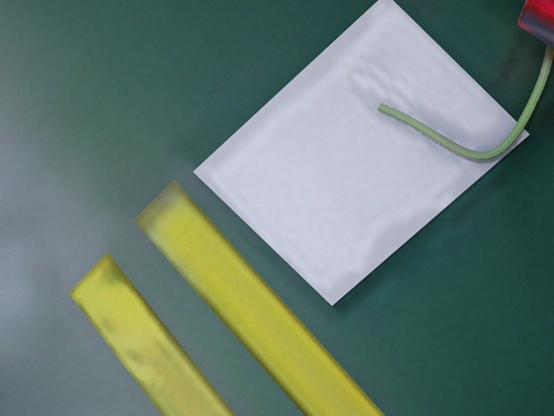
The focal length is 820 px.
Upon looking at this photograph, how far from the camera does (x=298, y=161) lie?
0.326 meters

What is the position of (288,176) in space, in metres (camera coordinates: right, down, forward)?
(0.005, -0.012, 0.325)

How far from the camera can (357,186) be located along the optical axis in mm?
320

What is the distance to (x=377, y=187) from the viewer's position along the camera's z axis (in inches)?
12.57

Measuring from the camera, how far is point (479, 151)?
0.313m

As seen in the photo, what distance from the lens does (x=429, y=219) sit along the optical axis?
31.4 centimetres

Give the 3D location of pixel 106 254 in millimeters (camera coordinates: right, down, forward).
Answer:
(-68, 19, 330)

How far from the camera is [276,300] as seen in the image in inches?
12.52

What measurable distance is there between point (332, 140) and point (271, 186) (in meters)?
0.030

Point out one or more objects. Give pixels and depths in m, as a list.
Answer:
- light green wire [464, 151]: 0.313 m

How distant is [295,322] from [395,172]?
7.0cm

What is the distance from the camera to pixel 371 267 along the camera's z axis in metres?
0.314

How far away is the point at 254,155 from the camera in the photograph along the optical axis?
32.8 cm

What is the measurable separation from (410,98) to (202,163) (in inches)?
3.41

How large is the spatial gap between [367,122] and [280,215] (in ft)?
0.166
